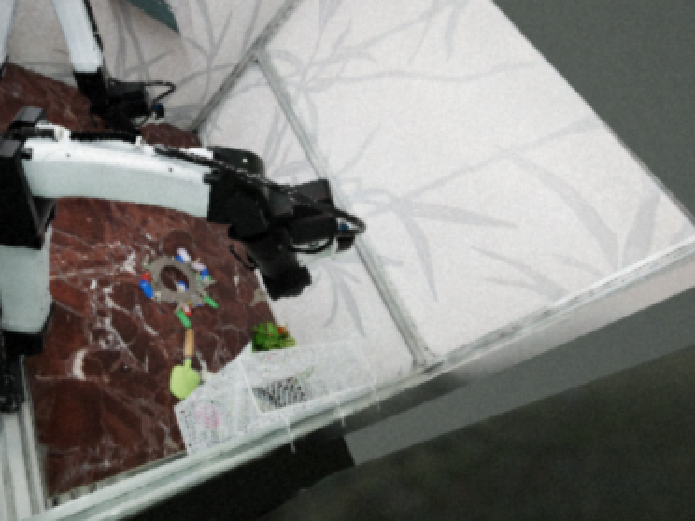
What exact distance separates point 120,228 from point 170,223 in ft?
0.574

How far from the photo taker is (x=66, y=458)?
1.929ft

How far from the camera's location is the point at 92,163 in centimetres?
36.4

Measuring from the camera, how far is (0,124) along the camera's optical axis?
841mm

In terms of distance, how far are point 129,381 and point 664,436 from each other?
2.693 feet

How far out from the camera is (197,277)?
1.055 metres

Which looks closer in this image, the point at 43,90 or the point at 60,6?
the point at 60,6

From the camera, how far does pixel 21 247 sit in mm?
404

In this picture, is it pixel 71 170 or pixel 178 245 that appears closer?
pixel 71 170

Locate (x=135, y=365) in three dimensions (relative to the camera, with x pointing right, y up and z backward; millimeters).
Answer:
(-467, -227, -780)

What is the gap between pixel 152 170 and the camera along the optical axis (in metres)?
0.385

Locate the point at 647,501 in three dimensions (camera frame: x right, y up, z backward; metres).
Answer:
(0.193, -0.163, -0.295)

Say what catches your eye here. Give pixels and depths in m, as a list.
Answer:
- large keyring [184, 295]: 0.982 m
- white wire mesh basket [187, 404]: 0.581 m

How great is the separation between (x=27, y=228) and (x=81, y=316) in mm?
452

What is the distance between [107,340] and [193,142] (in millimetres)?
933

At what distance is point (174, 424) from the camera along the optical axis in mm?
777

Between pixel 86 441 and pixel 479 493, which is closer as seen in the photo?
pixel 479 493

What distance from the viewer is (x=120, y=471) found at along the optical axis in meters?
0.644
